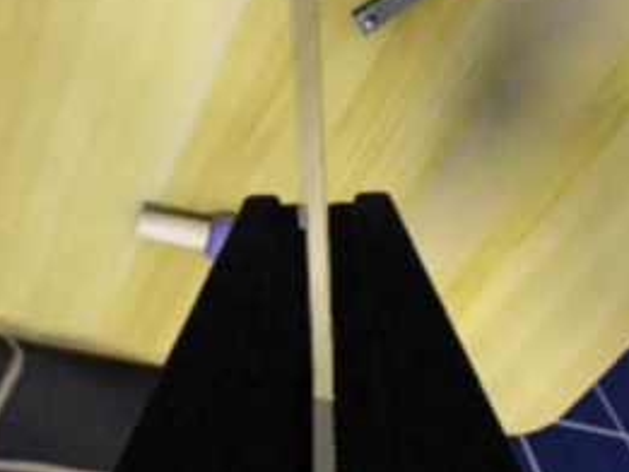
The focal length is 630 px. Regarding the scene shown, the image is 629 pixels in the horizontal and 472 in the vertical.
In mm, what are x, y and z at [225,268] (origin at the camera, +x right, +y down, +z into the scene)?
(-8, 3, 55)

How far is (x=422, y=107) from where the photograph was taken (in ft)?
1.223

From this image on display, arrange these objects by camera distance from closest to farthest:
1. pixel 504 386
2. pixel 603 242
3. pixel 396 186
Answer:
pixel 396 186 < pixel 603 242 < pixel 504 386

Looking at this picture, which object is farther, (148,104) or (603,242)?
(603,242)

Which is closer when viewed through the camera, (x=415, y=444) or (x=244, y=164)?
(x=415, y=444)

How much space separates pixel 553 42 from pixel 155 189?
255mm

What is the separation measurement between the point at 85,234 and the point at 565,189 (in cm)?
32.0

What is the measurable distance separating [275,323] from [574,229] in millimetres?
447

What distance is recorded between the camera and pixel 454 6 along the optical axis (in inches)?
13.14

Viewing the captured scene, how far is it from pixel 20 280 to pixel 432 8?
313 millimetres

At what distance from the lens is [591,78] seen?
14.70 inches

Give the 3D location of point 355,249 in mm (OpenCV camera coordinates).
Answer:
(4, 1, 59)

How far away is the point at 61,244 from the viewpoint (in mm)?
407

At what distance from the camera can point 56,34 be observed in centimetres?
32.0

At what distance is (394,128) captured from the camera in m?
0.380

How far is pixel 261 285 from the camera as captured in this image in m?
0.053

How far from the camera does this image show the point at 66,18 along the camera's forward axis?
0.315 m
